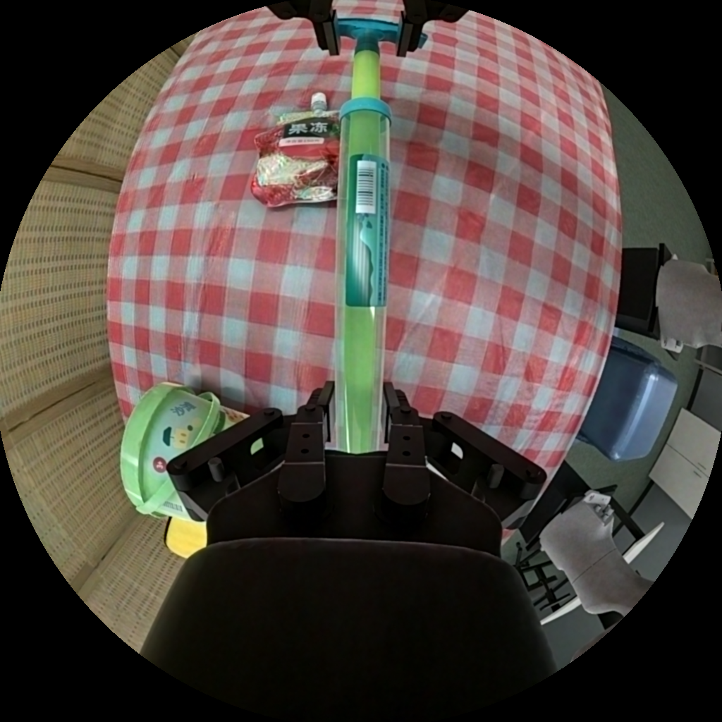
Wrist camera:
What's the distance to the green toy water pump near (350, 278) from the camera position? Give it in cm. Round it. 12 centimetres
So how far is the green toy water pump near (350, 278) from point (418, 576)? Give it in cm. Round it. 11 centimetres
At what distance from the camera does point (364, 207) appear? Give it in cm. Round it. 10 centimetres
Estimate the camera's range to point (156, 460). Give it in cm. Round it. 15 centimetres
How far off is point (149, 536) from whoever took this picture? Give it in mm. 454 millimetres
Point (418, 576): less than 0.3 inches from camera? nope
